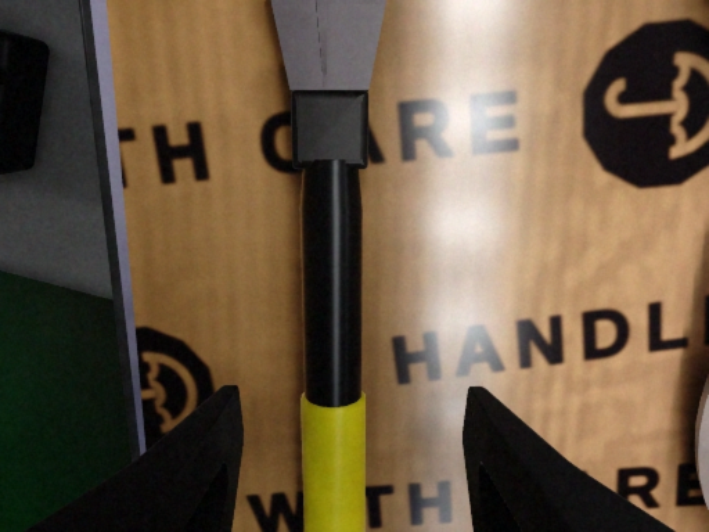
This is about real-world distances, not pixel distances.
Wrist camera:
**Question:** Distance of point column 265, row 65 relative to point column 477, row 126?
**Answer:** approximately 4.6 centimeters

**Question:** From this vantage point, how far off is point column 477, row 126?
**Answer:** approximately 12.1 centimeters

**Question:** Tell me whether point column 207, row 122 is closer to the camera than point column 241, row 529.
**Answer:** yes

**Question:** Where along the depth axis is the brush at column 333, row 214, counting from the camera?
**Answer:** approximately 11.2 centimeters

